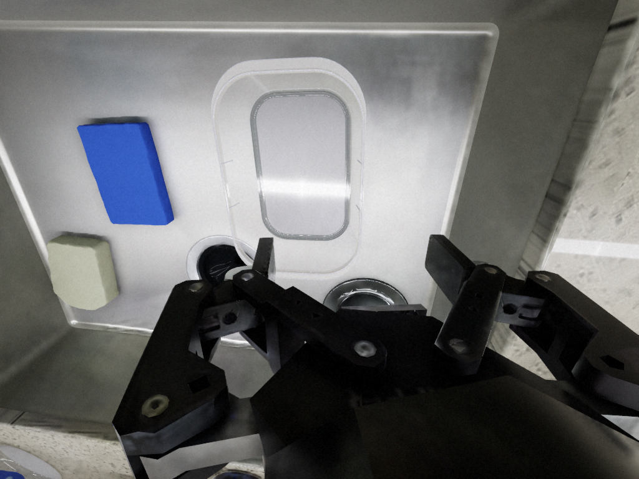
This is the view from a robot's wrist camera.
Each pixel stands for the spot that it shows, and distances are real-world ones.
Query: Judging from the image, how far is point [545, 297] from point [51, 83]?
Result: 45.7 centimetres
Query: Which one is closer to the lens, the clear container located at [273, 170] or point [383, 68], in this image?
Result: Point [383, 68]
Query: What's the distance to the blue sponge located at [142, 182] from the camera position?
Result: 32.8 centimetres
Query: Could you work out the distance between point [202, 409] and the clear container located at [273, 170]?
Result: 27.5 centimetres
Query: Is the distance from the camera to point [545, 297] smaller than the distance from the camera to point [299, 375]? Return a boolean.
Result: False
